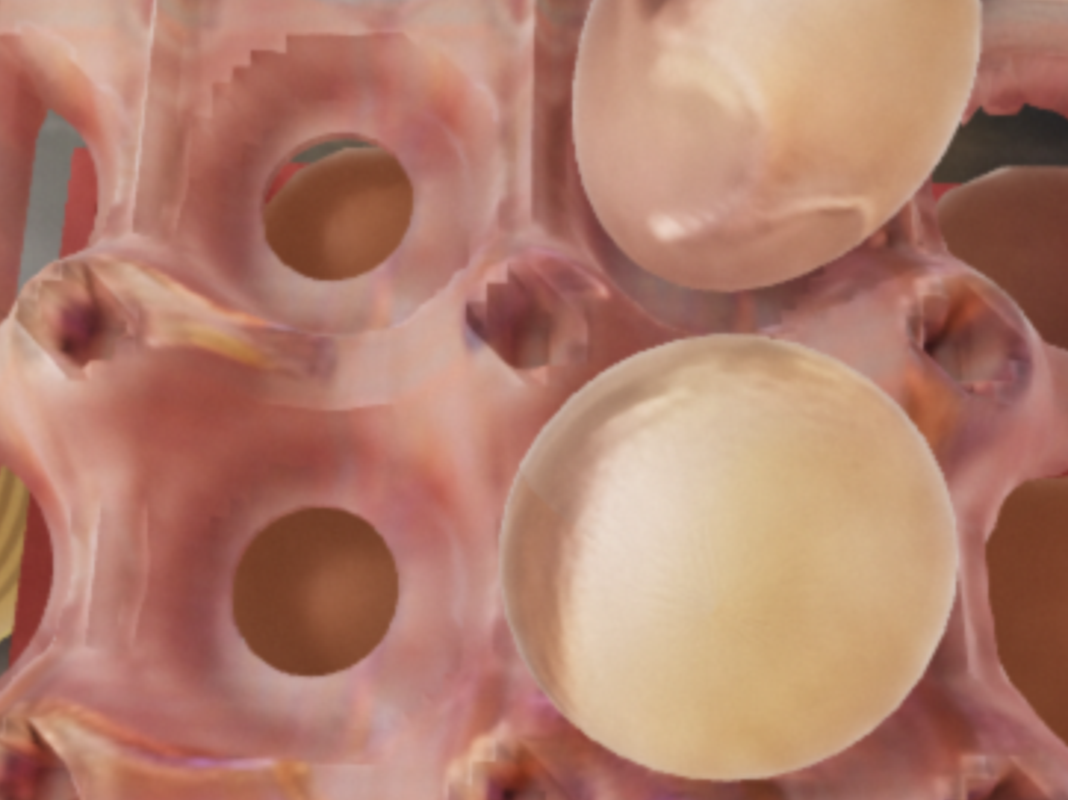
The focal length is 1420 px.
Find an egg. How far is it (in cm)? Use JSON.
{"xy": [730, 482], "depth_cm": 11.7}
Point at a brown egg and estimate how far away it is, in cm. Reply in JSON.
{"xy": [836, 28], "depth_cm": 13.4}
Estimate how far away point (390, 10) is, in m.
0.177
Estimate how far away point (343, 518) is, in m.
0.181
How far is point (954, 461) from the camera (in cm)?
15.2
